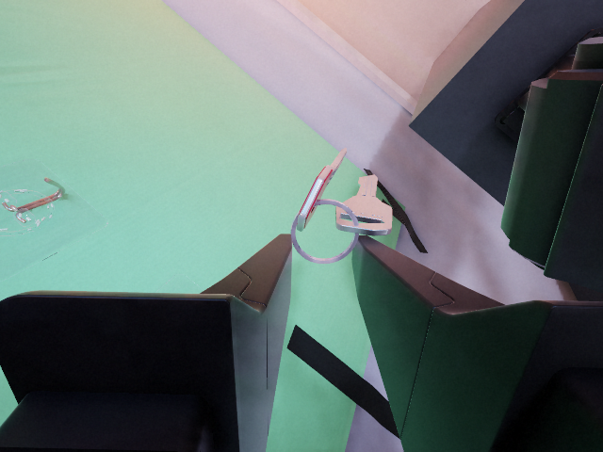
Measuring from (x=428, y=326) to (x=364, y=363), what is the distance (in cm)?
17.4

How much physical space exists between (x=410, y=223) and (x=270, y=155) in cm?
19.4

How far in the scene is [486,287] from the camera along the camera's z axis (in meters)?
0.420

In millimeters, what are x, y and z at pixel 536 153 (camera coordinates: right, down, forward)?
(84, -26, 121)

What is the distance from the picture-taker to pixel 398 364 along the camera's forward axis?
0.076 m

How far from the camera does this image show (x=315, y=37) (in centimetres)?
81.4

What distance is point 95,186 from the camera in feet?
0.620

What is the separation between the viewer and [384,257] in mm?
87

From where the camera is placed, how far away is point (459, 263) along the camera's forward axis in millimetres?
422

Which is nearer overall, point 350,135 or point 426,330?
point 426,330

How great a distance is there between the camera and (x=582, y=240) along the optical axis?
0.364 feet

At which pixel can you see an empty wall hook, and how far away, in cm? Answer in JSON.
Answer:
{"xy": [8, 202], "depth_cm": 15.0}

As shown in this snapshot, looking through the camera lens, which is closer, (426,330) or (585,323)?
(585,323)

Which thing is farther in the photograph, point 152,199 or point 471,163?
point 471,163

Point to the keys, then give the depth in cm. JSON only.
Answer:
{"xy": [355, 211], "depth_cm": 11.2}

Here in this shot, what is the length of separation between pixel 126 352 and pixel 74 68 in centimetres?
28.9

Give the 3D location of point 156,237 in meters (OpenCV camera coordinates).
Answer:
(-0.085, 0.007, 0.191)

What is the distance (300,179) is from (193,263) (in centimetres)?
16.2

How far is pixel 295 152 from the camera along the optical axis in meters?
0.359
